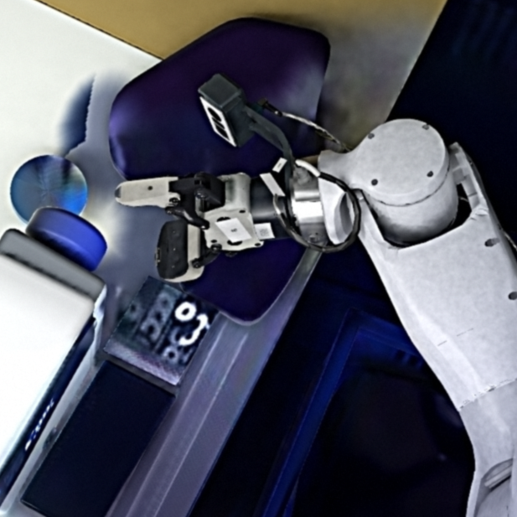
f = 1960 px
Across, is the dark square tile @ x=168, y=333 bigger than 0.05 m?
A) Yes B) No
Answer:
A) Yes
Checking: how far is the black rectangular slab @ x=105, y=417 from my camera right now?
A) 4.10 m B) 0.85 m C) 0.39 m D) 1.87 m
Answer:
D) 1.87 m
